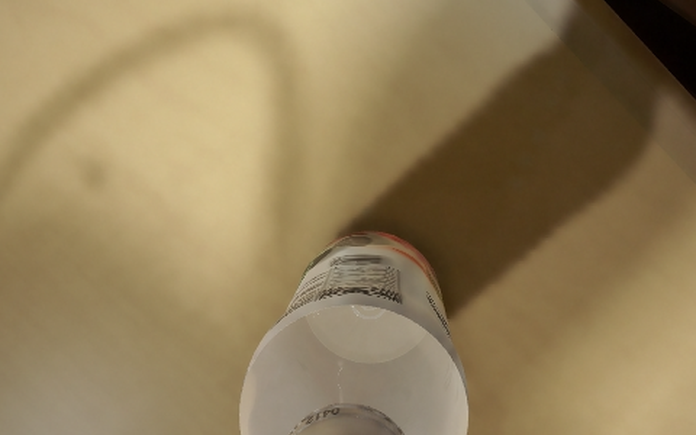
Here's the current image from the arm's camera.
How far is the spot at pixel 212,99 from the spot at pixel 440,87 in metres? Roughly is fine.
About 0.11 m.
i need the depth for the spot at pixel 367,77
Measure in metres. Roughly is fine.
I'd say 0.35 m.
How far does the spot at pixel 602,166 sit from the spot at pixel 367,77 in metres? Roughly is fine.
0.12 m or so.
Give the depth of the spot at pixel 602,166 relative to the camera. Measure in metres. Roughly is fine.
It's roughly 0.35 m from the lens.
Estimate the distance from the camera to the spot at pixel 627,284. Measure in metres. Roughly is fine.
The depth is 0.36 m.
What depth does the camera see the spot at pixel 688,174 at in metres? Roughly is fine.
Around 0.35 m.
